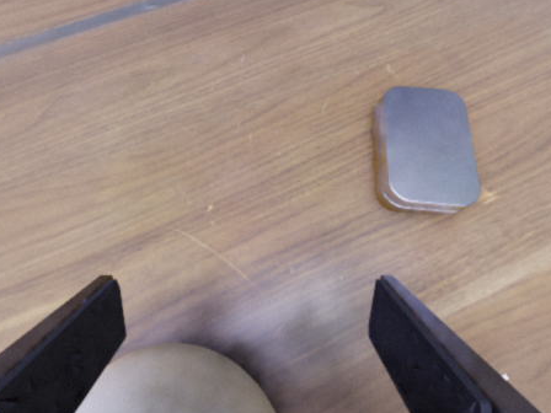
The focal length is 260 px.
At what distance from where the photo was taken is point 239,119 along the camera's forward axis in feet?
0.701

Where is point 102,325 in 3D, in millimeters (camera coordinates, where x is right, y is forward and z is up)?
(-53, 75, -36)

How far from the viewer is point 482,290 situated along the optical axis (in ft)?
0.583

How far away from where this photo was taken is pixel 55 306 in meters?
0.160

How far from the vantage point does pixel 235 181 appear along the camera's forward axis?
0.195 meters

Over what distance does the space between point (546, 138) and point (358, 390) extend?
24.3 centimetres

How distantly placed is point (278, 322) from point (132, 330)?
3.70 inches

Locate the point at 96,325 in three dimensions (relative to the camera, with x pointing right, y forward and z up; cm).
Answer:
(-5.3, 7.2, -3.5)

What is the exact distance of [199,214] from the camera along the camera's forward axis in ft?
0.608

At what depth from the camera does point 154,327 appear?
159mm

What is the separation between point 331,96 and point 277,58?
2.46 inches

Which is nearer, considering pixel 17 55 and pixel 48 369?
pixel 48 369

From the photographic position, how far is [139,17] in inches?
9.75

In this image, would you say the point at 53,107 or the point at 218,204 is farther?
the point at 53,107

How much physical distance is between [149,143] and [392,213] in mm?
195

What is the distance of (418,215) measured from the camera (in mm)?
193

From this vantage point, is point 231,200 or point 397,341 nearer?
point 397,341
